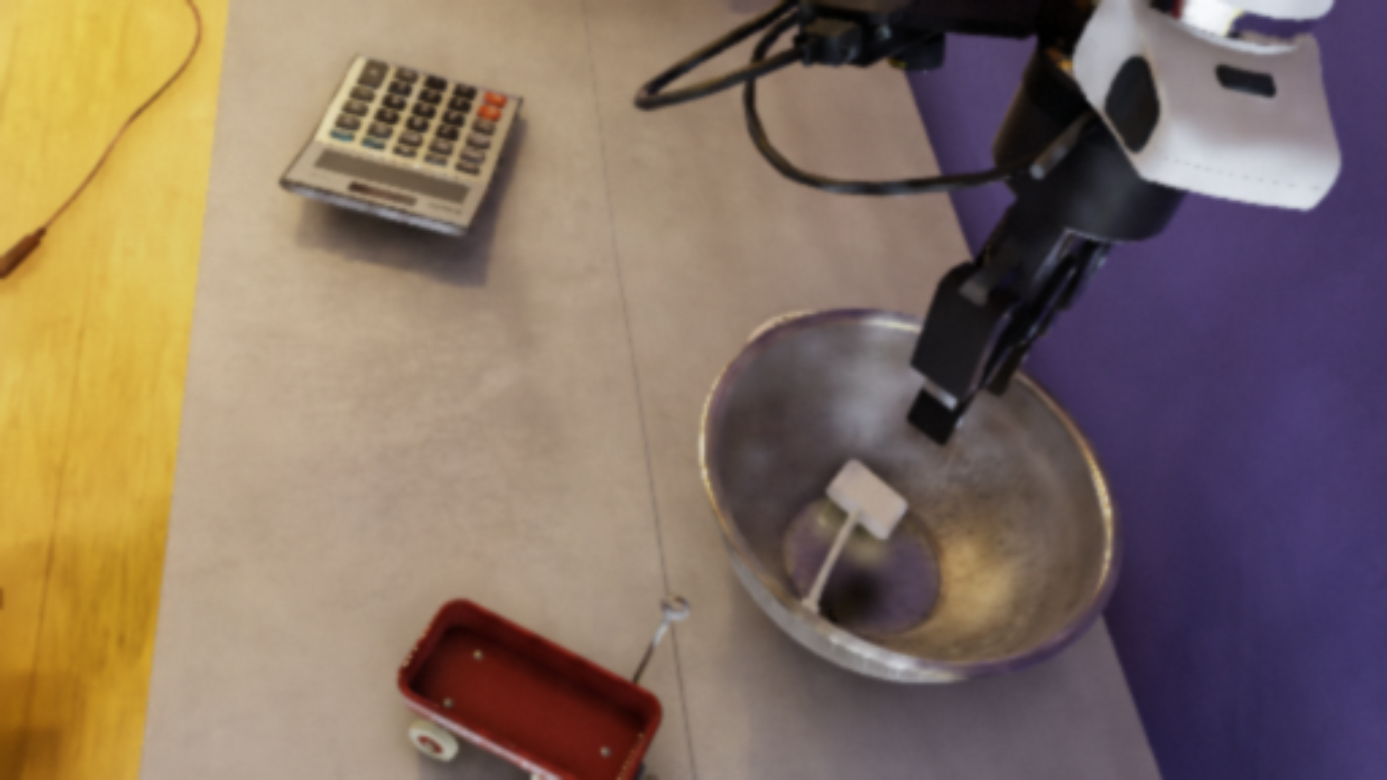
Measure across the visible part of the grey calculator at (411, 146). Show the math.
Physical size ≈ 10.1 cm
Opposite edges: (319, 121), (497, 170)
Size in the image = √((497 − 319)² + (170 − 121)²) = 185 px
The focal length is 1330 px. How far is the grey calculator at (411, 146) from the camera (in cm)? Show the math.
Distance = focal length × physical size / size in the image = 1330 × 10.1 / 185 = 72.6 cm
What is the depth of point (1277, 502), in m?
0.593
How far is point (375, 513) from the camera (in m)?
0.611
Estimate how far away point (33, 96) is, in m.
1.760
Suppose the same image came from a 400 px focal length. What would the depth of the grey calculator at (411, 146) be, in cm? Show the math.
Distance = focal length × physical size / size in the image = 400 × 10.1 / 185 = 21.8 cm
